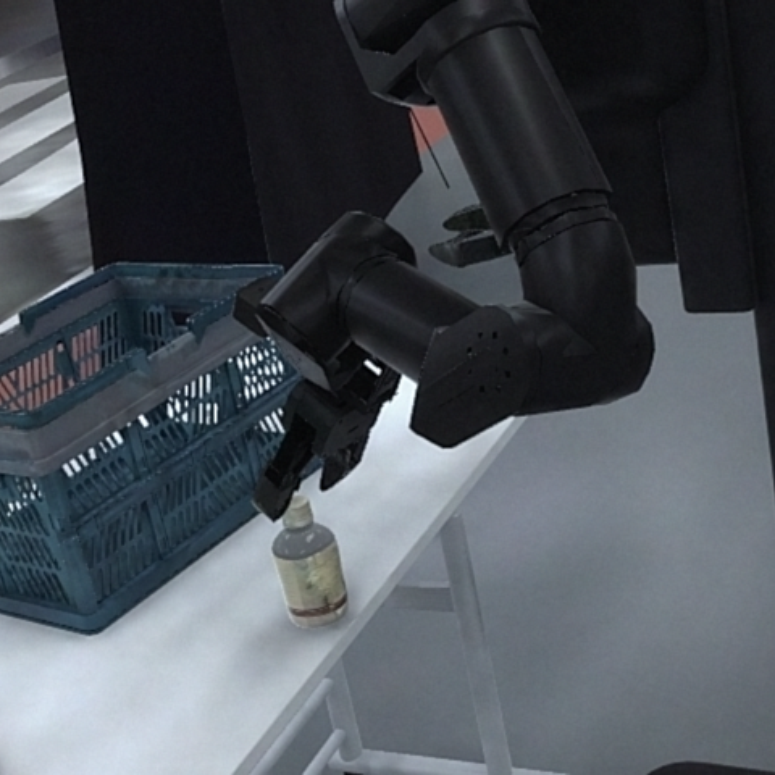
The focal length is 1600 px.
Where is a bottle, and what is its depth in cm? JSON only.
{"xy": [301, 564], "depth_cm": 155.9}
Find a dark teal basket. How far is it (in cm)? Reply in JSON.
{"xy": [168, 515], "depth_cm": 177.0}
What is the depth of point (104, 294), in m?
2.063
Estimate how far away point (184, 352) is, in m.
1.764
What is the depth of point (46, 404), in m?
1.618
